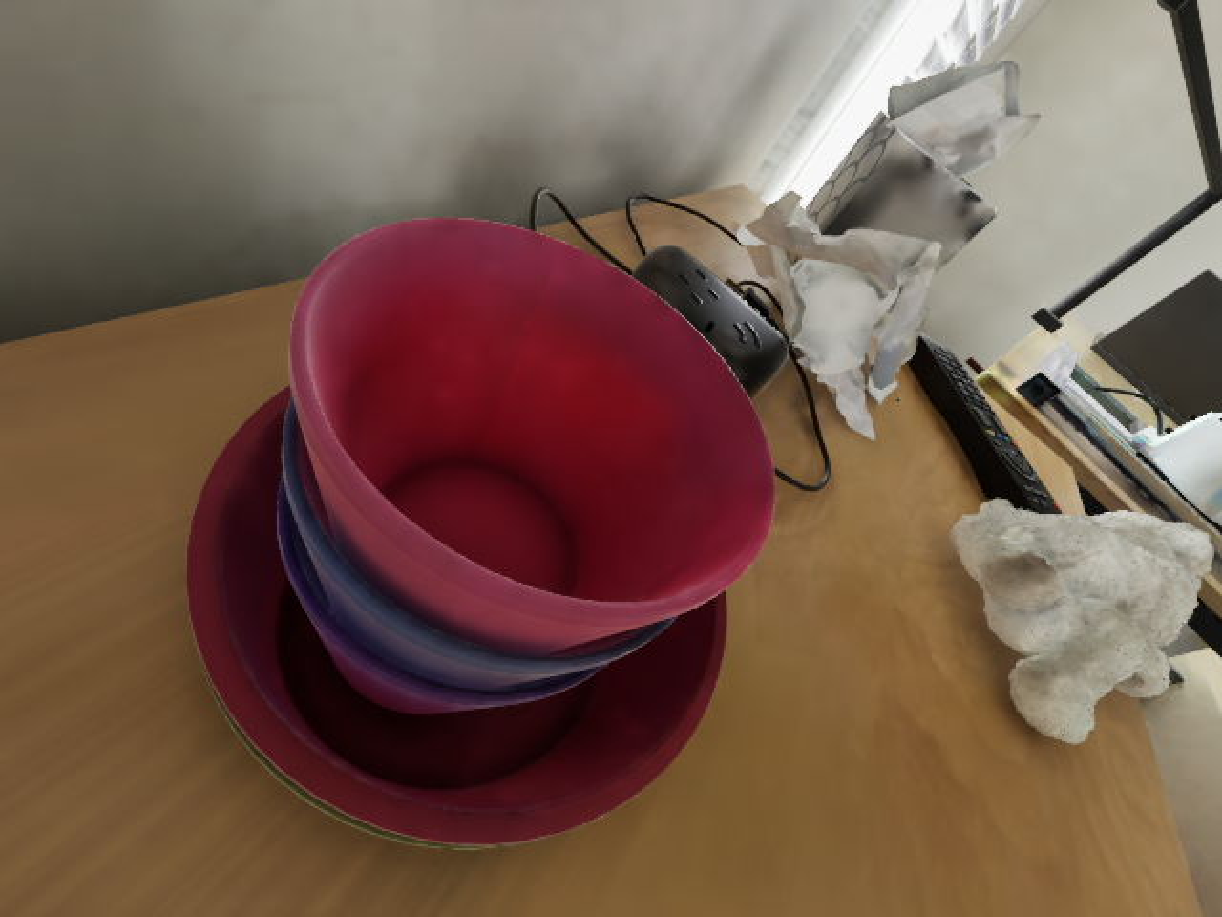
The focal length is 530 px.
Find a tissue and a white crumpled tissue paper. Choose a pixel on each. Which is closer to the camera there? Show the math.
Tissue: pixel (984, 111), depth ≈ 42.1 cm
White crumpled tissue paper: pixel (823, 287), depth ≈ 34.1 cm
Compare the depths: 34.1 < 42.1
Closer to the camera: white crumpled tissue paper
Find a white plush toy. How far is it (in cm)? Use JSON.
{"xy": [1096, 597], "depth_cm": 28.3}
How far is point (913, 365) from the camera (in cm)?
49.8
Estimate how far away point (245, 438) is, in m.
0.10
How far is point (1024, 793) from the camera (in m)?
0.24
